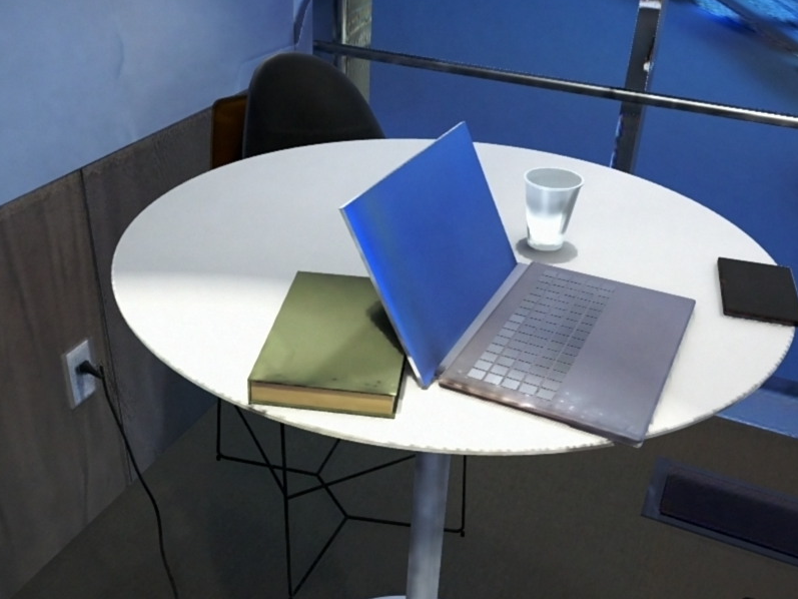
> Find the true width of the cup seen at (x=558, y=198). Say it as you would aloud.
Sixty-one millimetres
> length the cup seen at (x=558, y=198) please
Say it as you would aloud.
One hundred fourteen millimetres
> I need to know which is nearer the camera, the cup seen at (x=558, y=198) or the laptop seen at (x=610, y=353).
The laptop
